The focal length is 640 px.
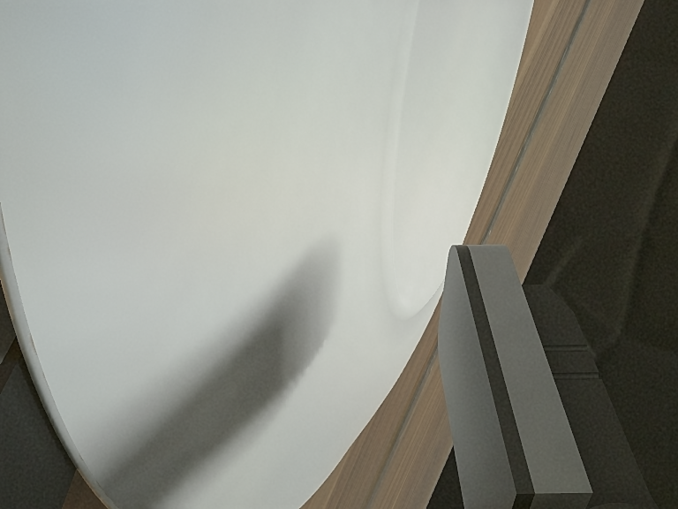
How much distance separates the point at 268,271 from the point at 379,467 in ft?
1.073

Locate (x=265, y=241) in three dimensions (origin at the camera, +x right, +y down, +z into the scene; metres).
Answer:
(-0.009, -0.002, 0.082)

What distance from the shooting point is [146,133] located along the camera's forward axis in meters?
0.064

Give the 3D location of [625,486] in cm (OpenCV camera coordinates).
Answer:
(2.7, 2.2, 6.0)

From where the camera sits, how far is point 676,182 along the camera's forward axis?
2.120ft

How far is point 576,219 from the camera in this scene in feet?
2.196

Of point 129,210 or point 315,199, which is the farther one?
point 315,199

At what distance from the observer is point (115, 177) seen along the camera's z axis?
0.063 metres

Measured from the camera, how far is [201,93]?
66 millimetres

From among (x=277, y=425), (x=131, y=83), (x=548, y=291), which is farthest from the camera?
(x=277, y=425)

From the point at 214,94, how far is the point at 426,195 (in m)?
0.084

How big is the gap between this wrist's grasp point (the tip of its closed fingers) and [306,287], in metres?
0.009

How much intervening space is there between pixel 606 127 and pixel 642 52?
9.5cm

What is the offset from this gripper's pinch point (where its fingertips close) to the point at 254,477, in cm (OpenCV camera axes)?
(-0.6, 3.2, 2.8)

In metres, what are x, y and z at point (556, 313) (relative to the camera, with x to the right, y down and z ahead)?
(0.026, 0.007, 0.078)

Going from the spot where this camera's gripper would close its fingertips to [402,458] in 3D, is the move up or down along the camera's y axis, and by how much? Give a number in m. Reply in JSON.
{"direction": "down", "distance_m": 0.130}

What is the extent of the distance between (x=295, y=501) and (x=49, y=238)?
11.4cm

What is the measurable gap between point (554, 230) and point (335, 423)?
0.584m

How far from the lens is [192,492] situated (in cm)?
10.2

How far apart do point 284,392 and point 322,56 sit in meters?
0.054

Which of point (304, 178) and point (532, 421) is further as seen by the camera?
point (304, 178)

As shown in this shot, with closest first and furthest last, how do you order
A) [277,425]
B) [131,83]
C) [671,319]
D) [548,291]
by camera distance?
[131,83], [548,291], [277,425], [671,319]

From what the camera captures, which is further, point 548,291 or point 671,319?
point 671,319

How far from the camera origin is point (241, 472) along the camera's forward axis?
0.110 m

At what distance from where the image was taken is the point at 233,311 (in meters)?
0.084

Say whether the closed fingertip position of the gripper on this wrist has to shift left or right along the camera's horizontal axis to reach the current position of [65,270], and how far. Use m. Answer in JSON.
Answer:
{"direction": "left", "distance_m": 0.018}

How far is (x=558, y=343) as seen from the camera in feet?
0.244
